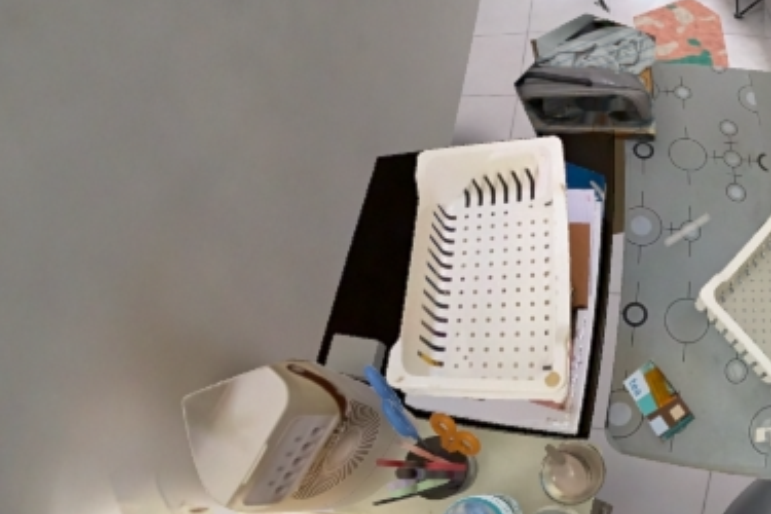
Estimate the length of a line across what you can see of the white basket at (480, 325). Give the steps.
Actual size ≈ 18.2 cm
Edge pixels: (411, 260), (569, 266)
Size in pixels = √((569 − 411)² + (266 − 260)²) = 158 px
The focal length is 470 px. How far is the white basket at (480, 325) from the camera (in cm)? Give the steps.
Distance = focal length × actual size / size in pixels = 470 × 18.2 / 158 = 54.1 cm
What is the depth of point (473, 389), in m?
0.432
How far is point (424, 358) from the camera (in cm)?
53.1
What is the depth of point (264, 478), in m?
0.449
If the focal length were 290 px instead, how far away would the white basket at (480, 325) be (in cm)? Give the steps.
Distance = focal length × actual size / size in pixels = 290 × 18.2 / 158 = 33.4 cm
